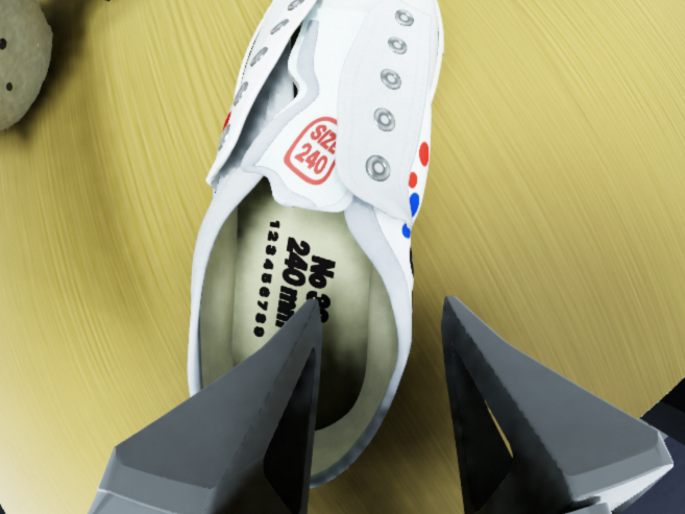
closer one (pixel [308, 364], pixel [553, 140]):
Pixel [308, 364]
pixel [70, 102] vs pixel [265, 254] nearer camera:
Pixel [265, 254]
camera depth of pixel [121, 105]:
18.6 cm
